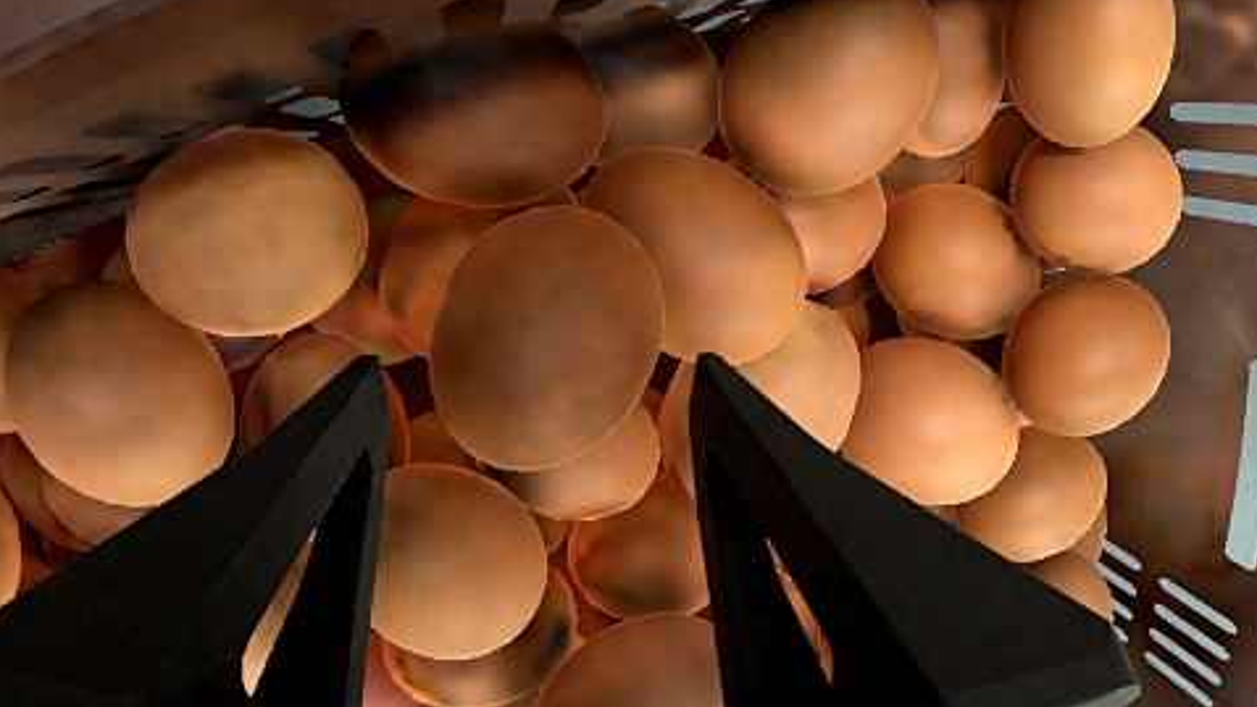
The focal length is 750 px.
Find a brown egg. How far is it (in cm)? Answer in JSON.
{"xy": [537, 356], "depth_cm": 10.7}
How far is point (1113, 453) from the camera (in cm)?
21.2
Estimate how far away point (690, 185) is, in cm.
13.9
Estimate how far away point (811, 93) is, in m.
0.131
